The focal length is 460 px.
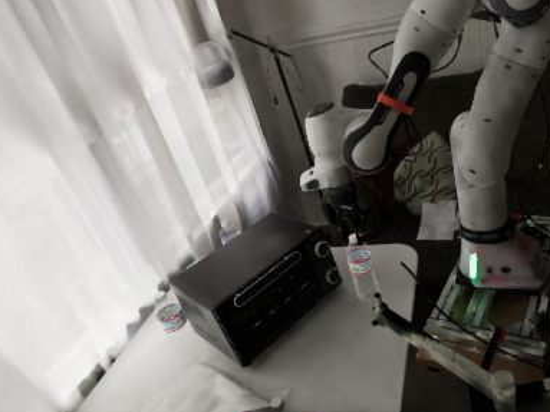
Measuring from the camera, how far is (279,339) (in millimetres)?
1191

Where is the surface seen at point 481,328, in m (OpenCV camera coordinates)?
(0.463, 0.273, 0.963)

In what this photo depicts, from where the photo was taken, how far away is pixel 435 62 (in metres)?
0.843

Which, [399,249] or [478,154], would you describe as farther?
[399,249]

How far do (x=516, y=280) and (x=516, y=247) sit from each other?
0.083 m

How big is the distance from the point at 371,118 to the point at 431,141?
1330 millimetres

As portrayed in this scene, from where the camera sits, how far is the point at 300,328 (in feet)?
3.943

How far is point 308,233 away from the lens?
120.2cm

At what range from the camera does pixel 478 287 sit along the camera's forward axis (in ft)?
3.490

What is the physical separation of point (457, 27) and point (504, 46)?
104 mm

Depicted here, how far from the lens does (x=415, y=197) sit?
205.4cm

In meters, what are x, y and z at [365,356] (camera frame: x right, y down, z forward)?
(0.215, 0.352, 1.048)

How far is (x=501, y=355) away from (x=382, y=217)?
1.212 m

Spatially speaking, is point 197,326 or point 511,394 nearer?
point 511,394

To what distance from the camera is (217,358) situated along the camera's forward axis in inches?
47.50

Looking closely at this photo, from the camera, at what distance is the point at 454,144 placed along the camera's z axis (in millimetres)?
960

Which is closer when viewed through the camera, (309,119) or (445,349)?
(445,349)
